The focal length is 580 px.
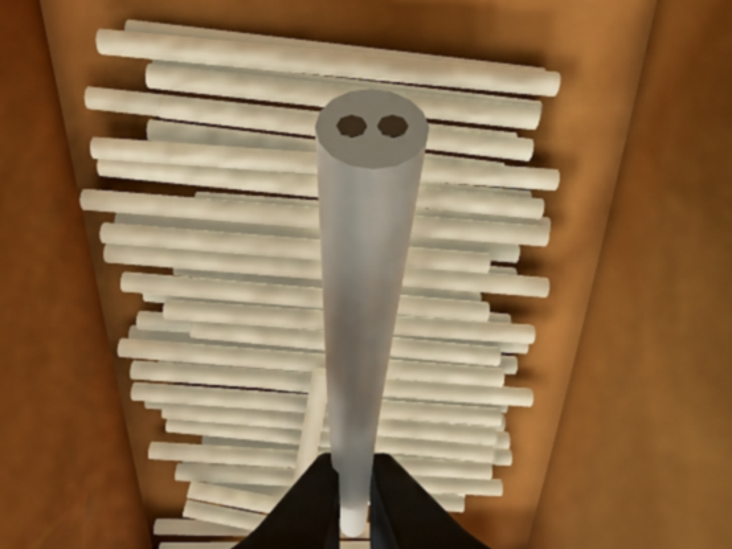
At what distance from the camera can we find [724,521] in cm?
12.3

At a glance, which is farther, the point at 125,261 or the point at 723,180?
the point at 125,261

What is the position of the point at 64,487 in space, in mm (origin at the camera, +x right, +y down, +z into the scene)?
(-88, 62, 168)

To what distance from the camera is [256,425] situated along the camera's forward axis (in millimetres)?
198

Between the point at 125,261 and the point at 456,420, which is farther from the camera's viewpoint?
the point at 456,420

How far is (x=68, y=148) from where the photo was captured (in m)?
0.163

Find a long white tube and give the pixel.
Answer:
(371, 132)

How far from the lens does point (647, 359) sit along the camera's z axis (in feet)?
0.509

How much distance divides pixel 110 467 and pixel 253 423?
5.3 cm

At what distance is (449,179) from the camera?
0.158 meters

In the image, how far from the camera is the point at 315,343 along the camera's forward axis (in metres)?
0.182

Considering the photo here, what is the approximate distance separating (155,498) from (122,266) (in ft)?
0.343

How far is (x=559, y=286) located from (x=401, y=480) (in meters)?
0.130

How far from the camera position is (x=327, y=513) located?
62 mm

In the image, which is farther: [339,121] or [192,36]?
[192,36]

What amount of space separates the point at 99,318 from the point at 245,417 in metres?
0.058

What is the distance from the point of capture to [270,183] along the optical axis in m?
0.157

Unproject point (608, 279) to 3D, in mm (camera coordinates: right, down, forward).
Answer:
(73, 2, 178)
